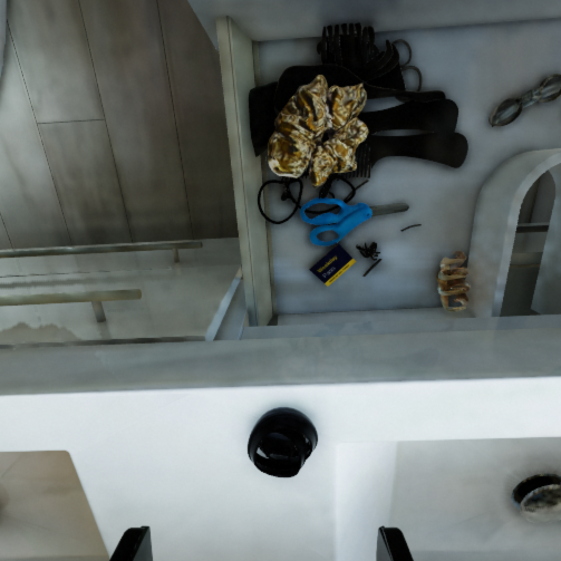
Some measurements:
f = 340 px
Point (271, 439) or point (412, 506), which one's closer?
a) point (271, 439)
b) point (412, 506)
a) point (271, 439)
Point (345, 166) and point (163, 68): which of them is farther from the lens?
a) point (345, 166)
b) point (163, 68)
b) point (163, 68)
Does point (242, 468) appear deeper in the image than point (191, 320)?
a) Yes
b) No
b) No
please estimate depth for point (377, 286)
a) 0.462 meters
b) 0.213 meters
a) 0.462 meters
